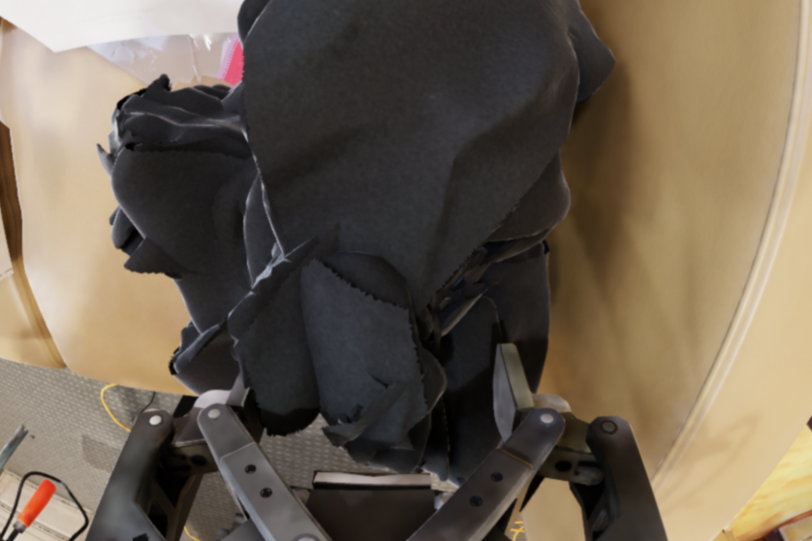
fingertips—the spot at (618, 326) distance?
approx 12.6 centimeters
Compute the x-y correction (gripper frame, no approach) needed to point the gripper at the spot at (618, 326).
right: 12.2 centimeters / down: 1.4 centimeters
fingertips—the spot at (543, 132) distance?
approx 10.4 centimeters
